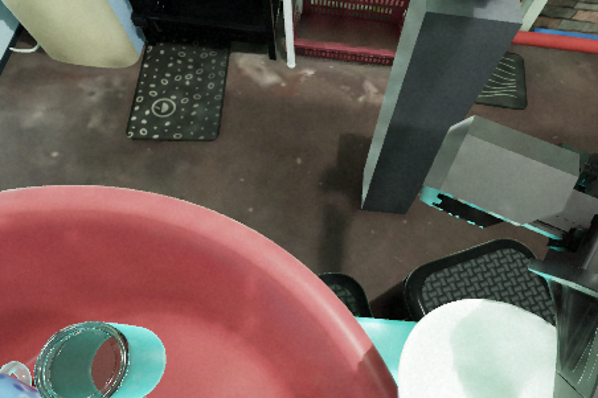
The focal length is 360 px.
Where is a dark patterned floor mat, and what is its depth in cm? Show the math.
Location: (179, 111)
Endpoints: (136, 84), (224, 95)
Span in pixels = √((224 − 136)² + (95 − 84)²) = 89 px
True span ≈ 29.9 cm
Depth = focal length × true span / span in pixels = 360 × 29.9 / 89 = 120.9 cm
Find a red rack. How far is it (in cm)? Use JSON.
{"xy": [322, 39], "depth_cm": 135.8}
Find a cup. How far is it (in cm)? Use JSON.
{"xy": [94, 378], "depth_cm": 25.4}
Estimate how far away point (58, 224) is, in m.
0.227
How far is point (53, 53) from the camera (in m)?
1.218
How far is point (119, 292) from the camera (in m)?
0.304
